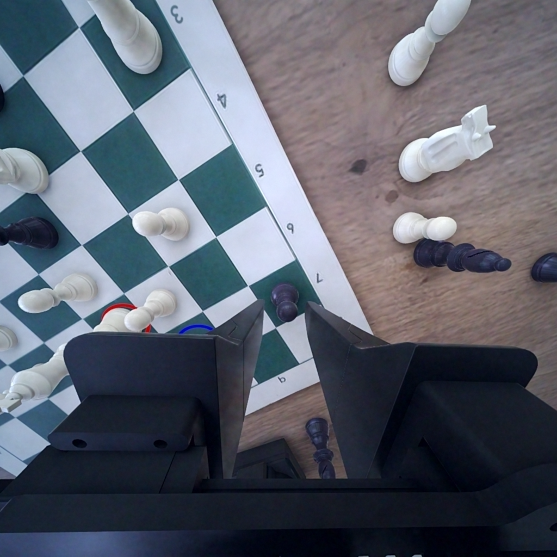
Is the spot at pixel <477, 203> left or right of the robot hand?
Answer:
For the spot at pixel <477, 203>, it's right.
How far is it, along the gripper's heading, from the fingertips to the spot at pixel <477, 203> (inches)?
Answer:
Something like 1.1 in.
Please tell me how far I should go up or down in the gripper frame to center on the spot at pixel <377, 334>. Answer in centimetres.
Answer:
Move the gripper 3.7 cm down.
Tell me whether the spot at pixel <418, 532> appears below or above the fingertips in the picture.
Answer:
In the picture, the spot at pixel <418, 532> is below the fingertips.
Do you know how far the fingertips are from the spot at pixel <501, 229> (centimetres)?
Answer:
15.9 cm away.
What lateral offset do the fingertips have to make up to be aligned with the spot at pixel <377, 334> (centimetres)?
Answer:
Approximately 7.6 cm to the right.
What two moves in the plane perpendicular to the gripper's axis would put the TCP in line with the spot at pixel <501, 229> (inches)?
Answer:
The gripper should go 5.9 in to the right and 1.7 in up.
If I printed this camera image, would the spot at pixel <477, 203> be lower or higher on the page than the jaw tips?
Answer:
The spot at pixel <477, 203> is higher in the camera image.
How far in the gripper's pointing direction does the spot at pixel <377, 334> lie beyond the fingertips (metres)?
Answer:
That'd be 0.023 m.
